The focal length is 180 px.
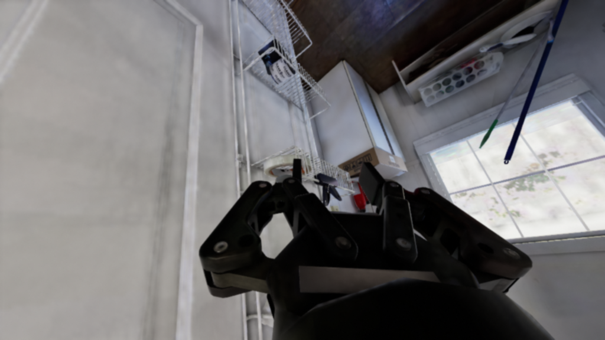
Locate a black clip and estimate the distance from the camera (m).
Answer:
(326,180), 0.367 m

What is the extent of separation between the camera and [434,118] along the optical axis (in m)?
1.46

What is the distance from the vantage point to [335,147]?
1.33 meters

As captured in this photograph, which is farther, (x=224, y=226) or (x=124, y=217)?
(x=124, y=217)

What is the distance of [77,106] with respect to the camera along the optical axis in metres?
0.21

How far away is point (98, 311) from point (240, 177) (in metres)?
0.23

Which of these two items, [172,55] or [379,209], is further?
[172,55]

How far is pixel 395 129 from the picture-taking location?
1.66m

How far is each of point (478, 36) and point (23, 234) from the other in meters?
2.03

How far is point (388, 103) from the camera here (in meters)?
1.74

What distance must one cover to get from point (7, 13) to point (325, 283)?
402mm

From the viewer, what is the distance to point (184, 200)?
0.27m

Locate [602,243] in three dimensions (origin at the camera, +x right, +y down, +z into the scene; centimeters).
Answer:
(142.4, 34.9, 86.5)

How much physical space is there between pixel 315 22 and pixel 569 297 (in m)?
2.00

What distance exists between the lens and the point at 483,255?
77mm

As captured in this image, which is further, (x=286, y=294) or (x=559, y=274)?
(x=559, y=274)

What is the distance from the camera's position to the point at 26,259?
0.15 m

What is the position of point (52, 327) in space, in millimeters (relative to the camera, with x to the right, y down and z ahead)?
(-204, 129, 149)
